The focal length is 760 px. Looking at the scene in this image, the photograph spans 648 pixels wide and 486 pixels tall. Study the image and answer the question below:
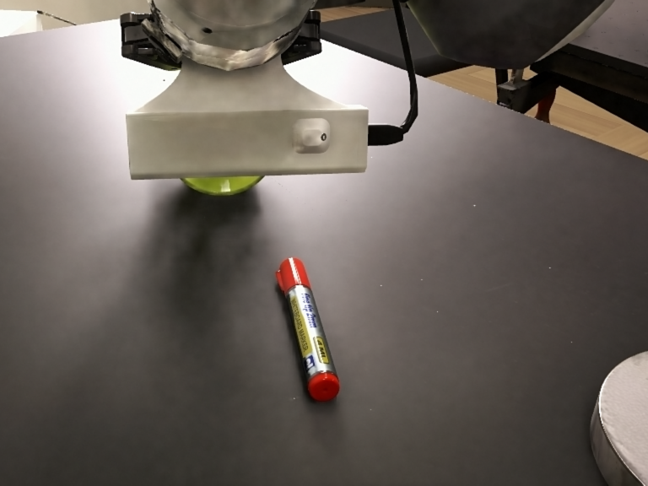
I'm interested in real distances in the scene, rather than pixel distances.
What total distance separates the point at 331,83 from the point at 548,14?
23.85 inches

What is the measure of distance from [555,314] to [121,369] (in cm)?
28.1

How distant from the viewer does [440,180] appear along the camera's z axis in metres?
0.679

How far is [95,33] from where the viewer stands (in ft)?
3.394

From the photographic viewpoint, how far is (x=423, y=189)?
2.170ft

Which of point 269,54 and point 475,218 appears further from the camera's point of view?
point 475,218

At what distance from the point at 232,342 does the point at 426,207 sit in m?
0.236

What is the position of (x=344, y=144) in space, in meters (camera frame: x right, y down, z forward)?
(0.011, -0.054, 0.422)

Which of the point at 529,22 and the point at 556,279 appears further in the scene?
the point at 556,279

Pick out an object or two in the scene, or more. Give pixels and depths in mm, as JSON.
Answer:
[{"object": "marker", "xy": [321, 360], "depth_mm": 428}]

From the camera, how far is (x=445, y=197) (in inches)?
25.56

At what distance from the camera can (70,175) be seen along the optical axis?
656mm

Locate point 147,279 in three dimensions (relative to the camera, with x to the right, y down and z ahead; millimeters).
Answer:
(-122, 25, 522)

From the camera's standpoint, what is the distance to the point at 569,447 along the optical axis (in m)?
0.405

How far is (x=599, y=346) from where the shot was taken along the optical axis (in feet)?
1.581

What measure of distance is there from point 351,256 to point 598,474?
0.234 meters

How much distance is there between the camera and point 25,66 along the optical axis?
0.903 meters

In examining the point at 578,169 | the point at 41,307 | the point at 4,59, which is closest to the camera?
the point at 41,307
